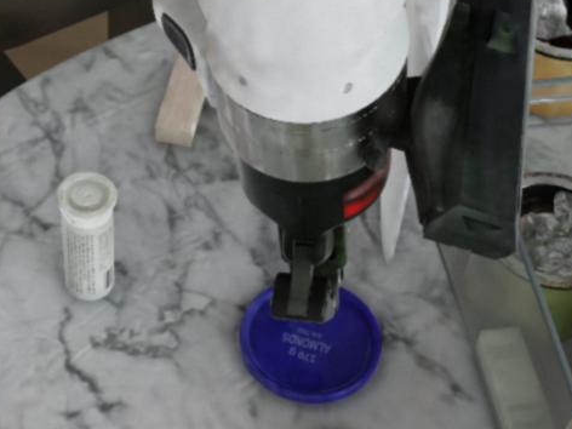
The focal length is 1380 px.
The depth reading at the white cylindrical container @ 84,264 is 0.814 m.
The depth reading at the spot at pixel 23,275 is 0.851 m.
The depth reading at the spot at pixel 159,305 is 0.846 m.
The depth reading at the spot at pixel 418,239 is 0.897 m.
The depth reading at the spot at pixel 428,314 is 0.860 m.
